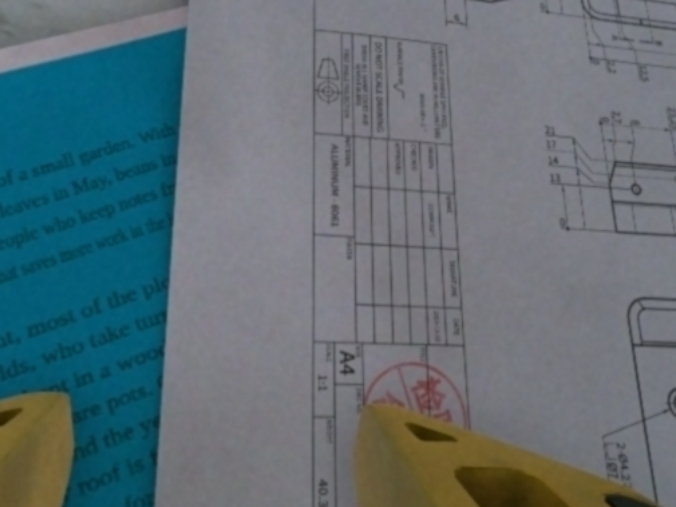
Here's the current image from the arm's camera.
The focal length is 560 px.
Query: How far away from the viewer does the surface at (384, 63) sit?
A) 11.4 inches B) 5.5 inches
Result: B
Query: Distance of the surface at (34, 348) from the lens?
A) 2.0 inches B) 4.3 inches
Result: B
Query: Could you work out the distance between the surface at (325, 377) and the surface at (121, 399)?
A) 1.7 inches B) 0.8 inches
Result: A
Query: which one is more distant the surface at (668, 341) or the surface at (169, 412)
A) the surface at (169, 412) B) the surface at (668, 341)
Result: B
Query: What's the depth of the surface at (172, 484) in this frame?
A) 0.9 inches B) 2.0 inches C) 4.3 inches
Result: C
